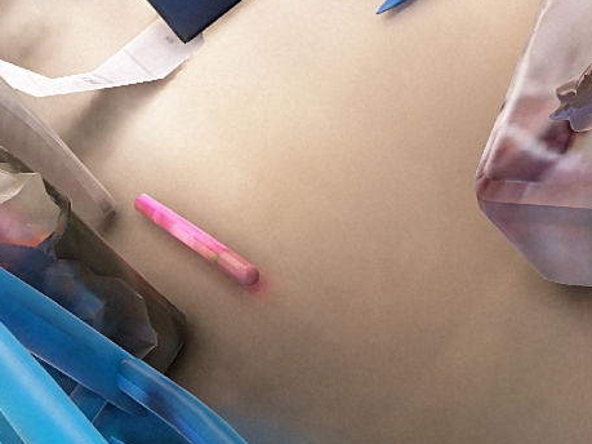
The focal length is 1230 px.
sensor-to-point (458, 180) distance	49 cm.
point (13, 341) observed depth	30 cm.
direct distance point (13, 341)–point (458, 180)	23 cm.
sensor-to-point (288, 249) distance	53 cm.
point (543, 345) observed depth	42 cm.
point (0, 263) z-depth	47 cm.
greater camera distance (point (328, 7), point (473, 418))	Point (328, 7).
